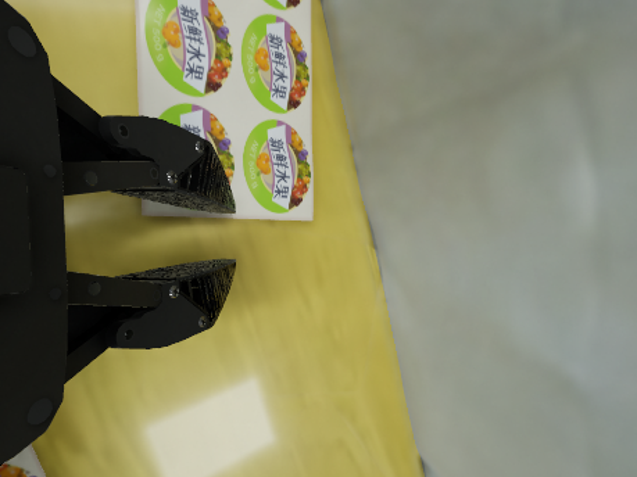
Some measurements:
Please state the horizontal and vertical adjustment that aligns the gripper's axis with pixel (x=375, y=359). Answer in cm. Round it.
Right: 8cm / down: 11cm.
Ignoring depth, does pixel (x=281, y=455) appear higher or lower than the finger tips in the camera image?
Lower.
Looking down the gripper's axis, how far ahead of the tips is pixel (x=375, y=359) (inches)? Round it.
4in.
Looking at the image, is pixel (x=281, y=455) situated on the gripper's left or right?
Right.
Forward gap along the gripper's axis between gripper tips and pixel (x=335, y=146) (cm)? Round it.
8cm.
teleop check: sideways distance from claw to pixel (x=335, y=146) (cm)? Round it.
Right: 5cm.
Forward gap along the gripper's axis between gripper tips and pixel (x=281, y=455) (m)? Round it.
0.05m.
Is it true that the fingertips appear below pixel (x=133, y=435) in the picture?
No.
